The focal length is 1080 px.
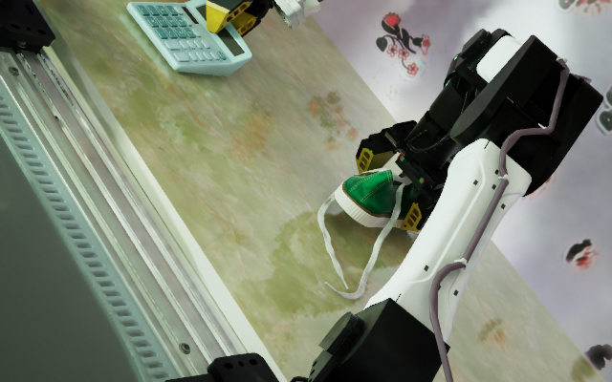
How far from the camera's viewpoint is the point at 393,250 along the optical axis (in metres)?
1.396

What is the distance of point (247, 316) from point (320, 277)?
0.178m

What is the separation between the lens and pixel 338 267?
49.18 inches

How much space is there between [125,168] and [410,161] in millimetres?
364

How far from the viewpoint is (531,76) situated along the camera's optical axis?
0.996 m

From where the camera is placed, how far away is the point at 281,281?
1.146 metres

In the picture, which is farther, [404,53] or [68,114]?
[404,53]

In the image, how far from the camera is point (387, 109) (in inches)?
70.16

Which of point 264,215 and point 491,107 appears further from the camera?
point 264,215

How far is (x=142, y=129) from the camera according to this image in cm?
117.9

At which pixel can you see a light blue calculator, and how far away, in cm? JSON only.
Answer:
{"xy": [218, 57], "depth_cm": 139.4}

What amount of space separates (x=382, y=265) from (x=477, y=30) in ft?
1.726

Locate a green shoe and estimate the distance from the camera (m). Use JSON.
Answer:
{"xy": [355, 192], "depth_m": 1.281}

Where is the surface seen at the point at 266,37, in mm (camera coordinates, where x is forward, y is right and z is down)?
(1644, -61, -234)

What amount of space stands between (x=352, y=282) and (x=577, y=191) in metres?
0.498

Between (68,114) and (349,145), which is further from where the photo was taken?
(349,145)

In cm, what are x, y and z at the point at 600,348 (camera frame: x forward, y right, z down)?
(156.7, 42.7, 22.9)

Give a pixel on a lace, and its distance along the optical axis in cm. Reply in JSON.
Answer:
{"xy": [366, 270], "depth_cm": 129.5}

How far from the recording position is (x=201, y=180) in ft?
3.894

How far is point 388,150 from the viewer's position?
1370mm
